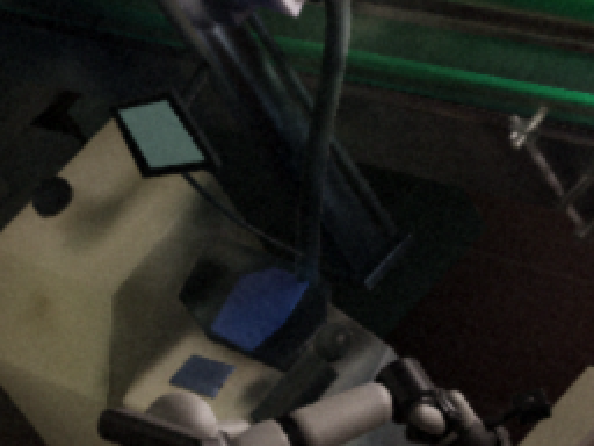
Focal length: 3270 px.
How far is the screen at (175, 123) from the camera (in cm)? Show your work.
Actual span ≈ 12.6 cm
Opposite edges: (161, 91), (198, 171)
Apparent span = sqrt((198 - 161)^2 + (171 - 91)^2) = 88 px
Distance from the camera = focal length * actual span / apparent span = 3270 * 12.6 / 88 = 468.2 cm
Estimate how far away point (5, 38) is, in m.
5.806
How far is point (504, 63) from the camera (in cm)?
481.3
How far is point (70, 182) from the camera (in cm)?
536.3
